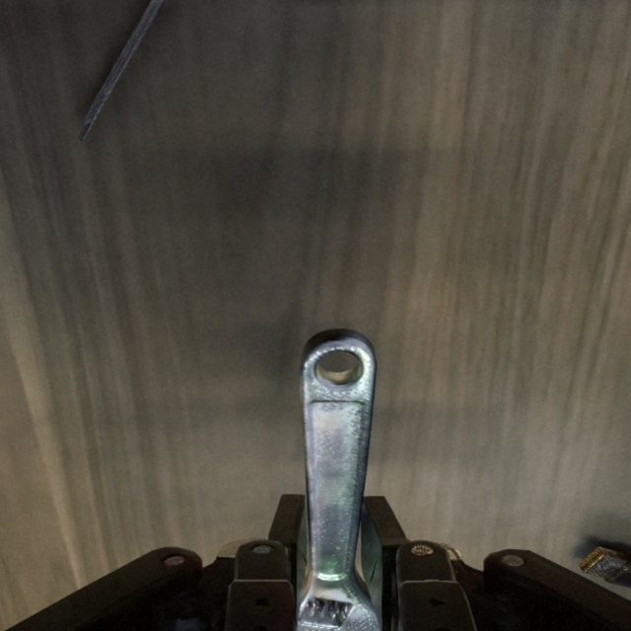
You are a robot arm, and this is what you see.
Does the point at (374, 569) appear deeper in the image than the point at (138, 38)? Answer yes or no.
No.
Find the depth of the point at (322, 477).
16.4 centimetres.
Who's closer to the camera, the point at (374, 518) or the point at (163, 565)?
The point at (163, 565).
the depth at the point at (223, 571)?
13.6 centimetres.
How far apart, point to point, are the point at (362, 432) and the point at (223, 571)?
4.6 centimetres.
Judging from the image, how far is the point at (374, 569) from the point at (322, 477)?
2.6 centimetres.
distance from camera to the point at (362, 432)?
15.3 centimetres.
